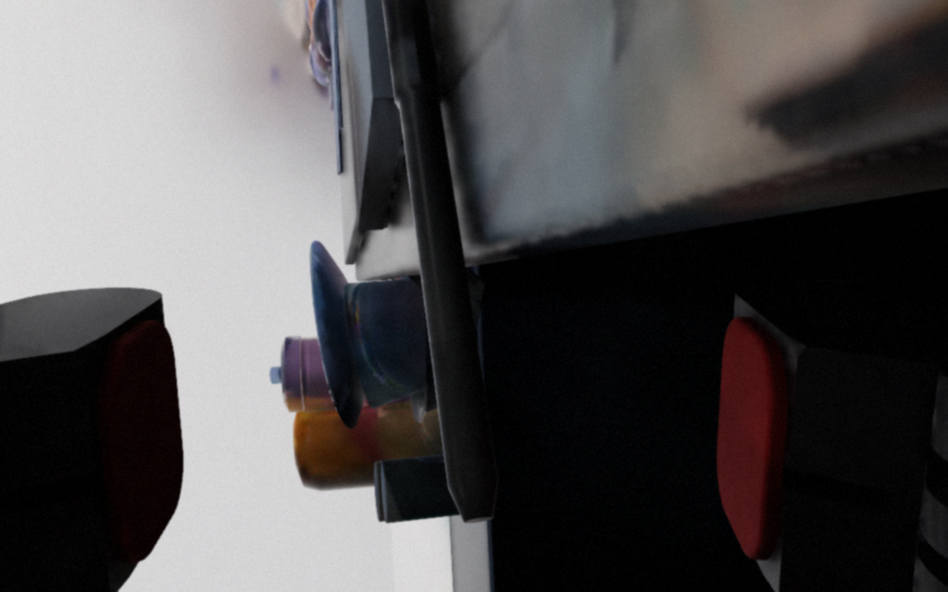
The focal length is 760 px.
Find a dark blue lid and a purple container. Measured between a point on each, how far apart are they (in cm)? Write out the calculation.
Dark blue lid: at (331, 327), depth ≈ 74.5 cm
Purple container: at (290, 371), depth ≈ 102.7 cm
Difference in the image plane ≈ 13.0 cm
Depth difference = 102.7 − 74.5 = 28.2 cm
Straight-line distance = √(difference in the image plane² + depth difference²) = √(13.0² + 28.2²) = 31.1 cm
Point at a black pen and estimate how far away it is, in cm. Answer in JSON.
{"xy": [446, 355], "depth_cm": 13.5}
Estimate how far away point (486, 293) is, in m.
0.656
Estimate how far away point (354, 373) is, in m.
0.780
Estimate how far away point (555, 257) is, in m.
0.668
